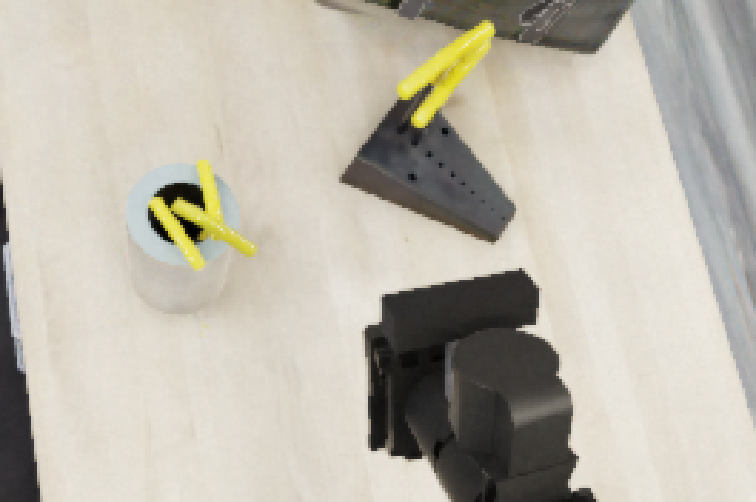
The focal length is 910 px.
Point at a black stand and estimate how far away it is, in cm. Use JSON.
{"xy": [386, 158], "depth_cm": 103.1}
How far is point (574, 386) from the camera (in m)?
1.064
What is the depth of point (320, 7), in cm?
111.2
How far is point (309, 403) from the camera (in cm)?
97.3
